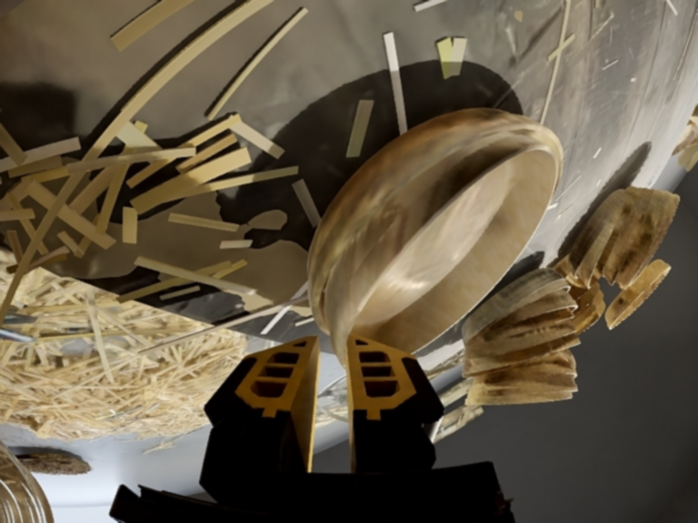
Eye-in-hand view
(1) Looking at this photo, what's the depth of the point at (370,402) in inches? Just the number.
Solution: 3.3
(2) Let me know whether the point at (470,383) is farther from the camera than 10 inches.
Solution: Yes.
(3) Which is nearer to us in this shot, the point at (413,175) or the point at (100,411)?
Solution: point at (413,175)
